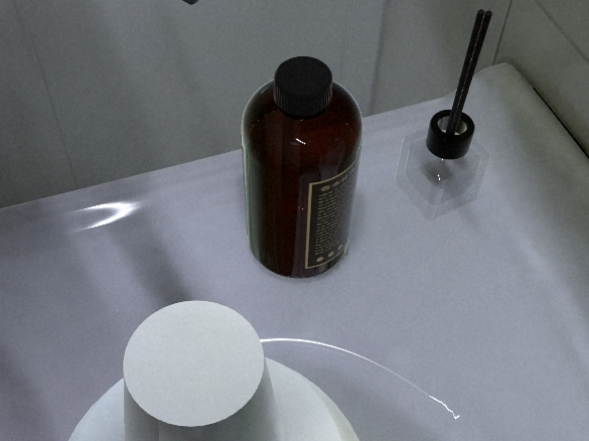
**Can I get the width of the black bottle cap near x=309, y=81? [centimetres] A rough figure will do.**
Roughly 3 centimetres

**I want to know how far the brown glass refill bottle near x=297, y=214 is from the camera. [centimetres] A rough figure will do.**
Roughly 47 centimetres

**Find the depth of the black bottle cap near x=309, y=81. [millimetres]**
Roughly 423 millimetres

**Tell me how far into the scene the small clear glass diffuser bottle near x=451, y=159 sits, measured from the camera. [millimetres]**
Roughly 526 millimetres

